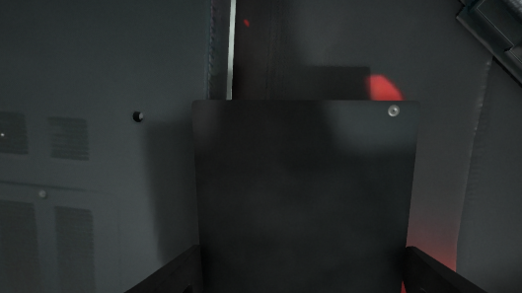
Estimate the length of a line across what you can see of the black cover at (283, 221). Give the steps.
True size ≈ 7.8 cm
Opposite edges: (198, 221), (408, 221)
Size in pixels = 408 - 198 = 210 px
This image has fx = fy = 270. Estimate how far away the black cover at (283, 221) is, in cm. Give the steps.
Depth = focal length × true size / size in pixels = 270 × 7.8 / 210 = 10.0 cm
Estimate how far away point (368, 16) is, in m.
0.134
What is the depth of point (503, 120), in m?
0.140
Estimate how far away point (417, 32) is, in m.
0.133
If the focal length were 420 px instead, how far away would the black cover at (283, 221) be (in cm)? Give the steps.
Depth = focal length × true size / size in pixels = 420 × 7.8 / 210 = 15.6 cm
